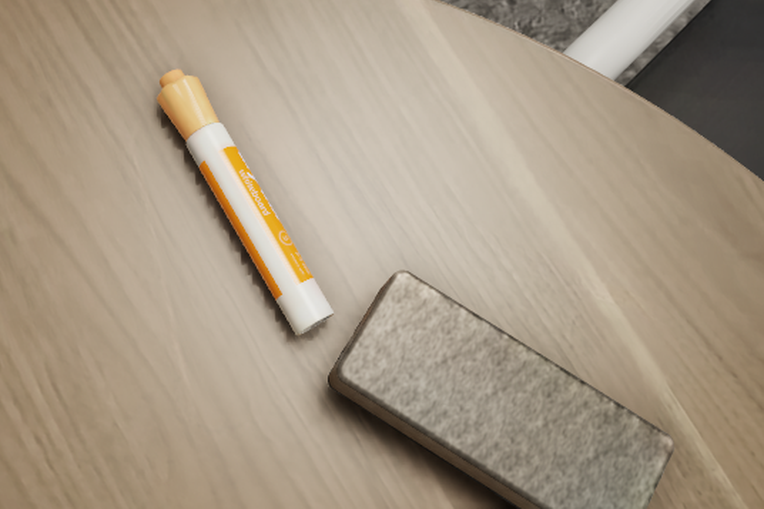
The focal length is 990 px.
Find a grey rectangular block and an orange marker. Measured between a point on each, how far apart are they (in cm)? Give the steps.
Grey rectangular block: at (468, 381), depth ≈ 37.5 cm
Orange marker: at (280, 255), depth ≈ 39.2 cm
Gap in the image plane ≈ 8.6 cm
Depth gap = 39.2 − 37.5 = 1.7 cm
Straight-line distance = √(gap in the image plane² + depth gap²) = √(8.6² + 1.7²) = 8.8 cm
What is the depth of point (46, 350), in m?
0.389
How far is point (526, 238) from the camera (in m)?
0.425
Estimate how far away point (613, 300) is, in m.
0.422
